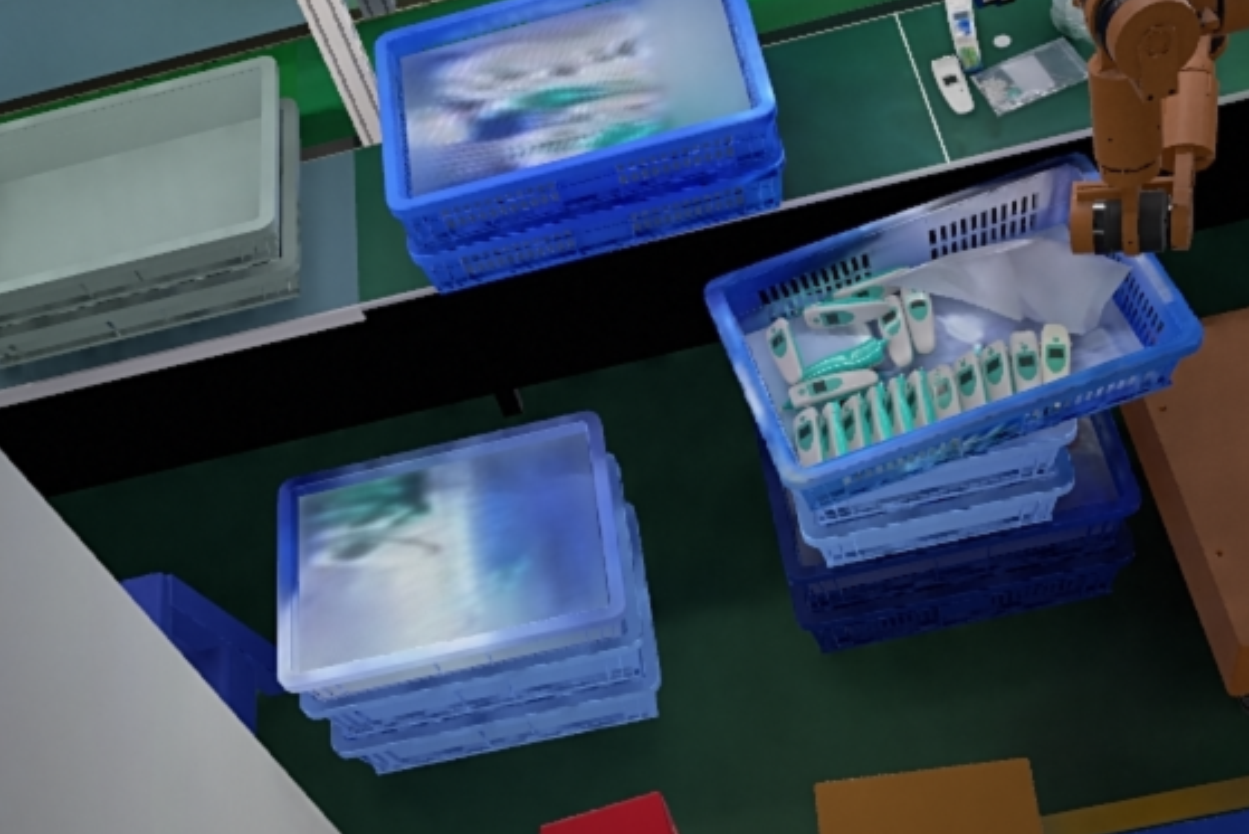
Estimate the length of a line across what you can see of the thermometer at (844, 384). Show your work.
True size ≈ 14.0 cm
Endpoints: (786, 400), (877, 375)
Size in pixels = √((877 - 786)² + (400 - 375)²) = 94 px
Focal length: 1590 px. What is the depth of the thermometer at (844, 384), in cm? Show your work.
Depth = focal length · true size / size in pixels = 1590 · 14.0 / 94 = 236.8 cm
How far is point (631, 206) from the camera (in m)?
2.32
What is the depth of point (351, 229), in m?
2.56
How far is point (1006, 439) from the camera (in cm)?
230.4
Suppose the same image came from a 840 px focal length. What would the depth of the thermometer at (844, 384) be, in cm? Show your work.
Depth = focal length · true size / size in pixels = 840 · 14.0 / 94 = 125.1 cm
